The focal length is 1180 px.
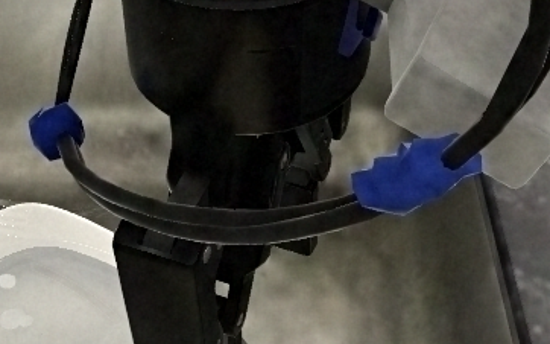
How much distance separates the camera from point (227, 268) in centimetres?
39.5

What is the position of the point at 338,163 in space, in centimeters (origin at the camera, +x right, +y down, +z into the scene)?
(3.4, -0.4, 64.3)

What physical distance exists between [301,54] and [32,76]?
32.7 centimetres

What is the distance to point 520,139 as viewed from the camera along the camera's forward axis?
0.275 metres

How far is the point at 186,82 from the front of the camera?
1.097 ft

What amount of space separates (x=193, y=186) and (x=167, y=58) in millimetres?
42

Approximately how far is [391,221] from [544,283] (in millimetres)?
216

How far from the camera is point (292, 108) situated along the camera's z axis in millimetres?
339

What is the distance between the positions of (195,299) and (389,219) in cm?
27.8

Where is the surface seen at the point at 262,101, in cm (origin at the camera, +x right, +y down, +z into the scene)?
(-0.4, -2.0, 33.4)

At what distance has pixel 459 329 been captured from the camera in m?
0.519

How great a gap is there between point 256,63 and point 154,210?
4.9 centimetres

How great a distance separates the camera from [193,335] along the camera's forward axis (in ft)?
1.182

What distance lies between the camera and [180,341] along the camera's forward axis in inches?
14.41

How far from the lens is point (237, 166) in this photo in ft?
1.167

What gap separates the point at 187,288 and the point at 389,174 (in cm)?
11.2

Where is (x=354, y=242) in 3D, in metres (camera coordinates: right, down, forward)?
(0.041, 0.036, 0.607)

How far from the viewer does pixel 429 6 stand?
0.290 meters
